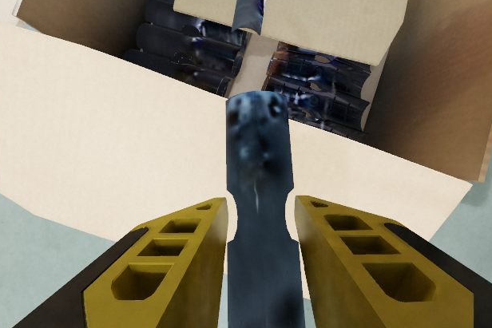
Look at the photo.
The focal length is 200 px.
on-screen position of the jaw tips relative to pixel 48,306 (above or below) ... Above.
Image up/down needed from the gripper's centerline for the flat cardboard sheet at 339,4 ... Up.
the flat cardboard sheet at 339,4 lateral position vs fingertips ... Right: 0.096 meters.
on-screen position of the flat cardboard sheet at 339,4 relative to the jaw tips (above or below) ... Above.
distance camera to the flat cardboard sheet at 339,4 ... 0.236 meters.
